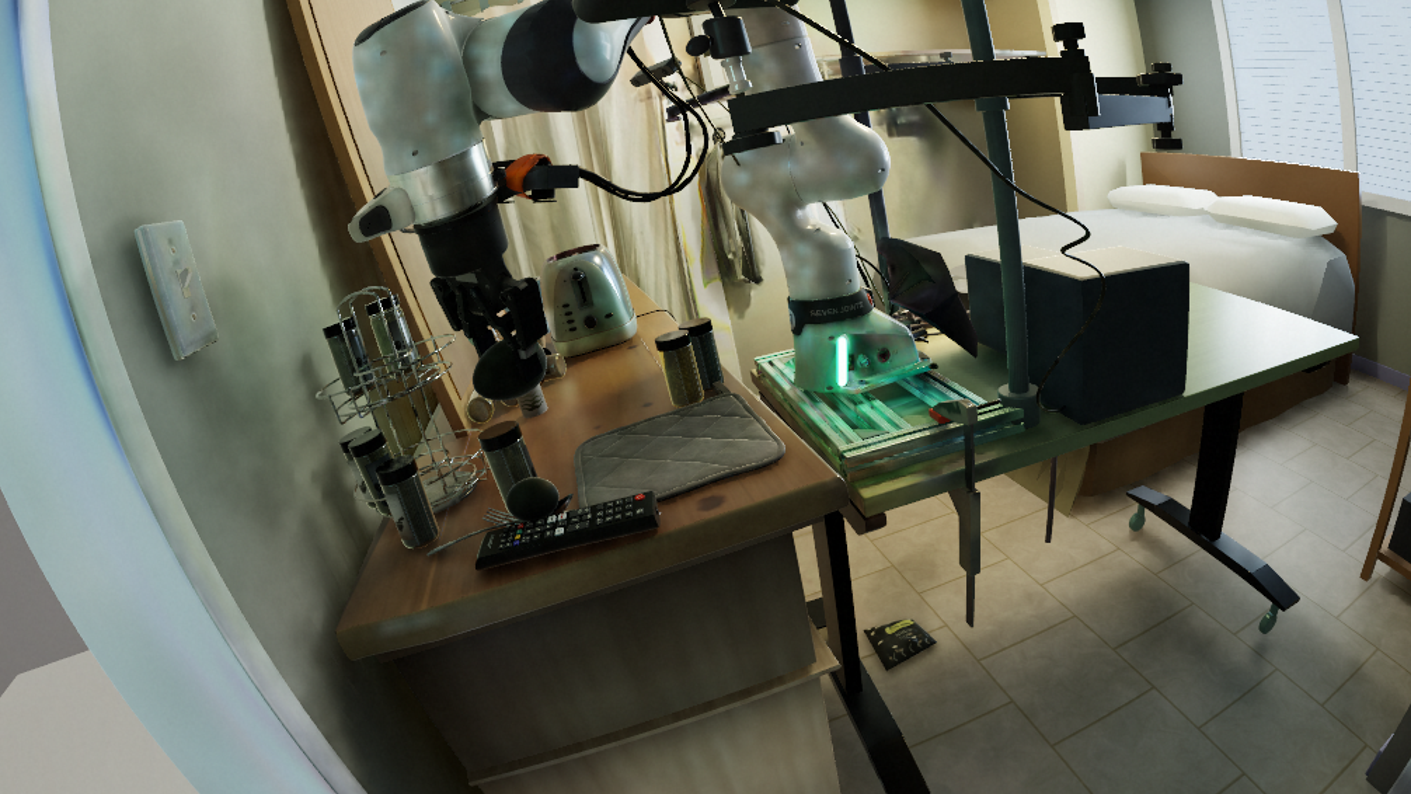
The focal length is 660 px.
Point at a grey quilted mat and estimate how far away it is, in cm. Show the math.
Position in the image: (602, 469)
Edge pixels: (576, 479), (759, 418)
Span in the image = sqrt((759 - 576)**2 + (479 - 418)**2) = 193 px
Real span ~ 21.1 cm
Depth = focal length * real span / span in the image = 660 * 21.1 / 193 = 72.2 cm
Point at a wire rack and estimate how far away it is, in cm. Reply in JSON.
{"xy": [435, 487], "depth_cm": 76.1}
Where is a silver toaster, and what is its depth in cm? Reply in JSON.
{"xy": [599, 288], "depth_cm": 114.7}
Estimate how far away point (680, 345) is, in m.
0.787
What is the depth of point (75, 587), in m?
0.310
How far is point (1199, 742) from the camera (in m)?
1.083
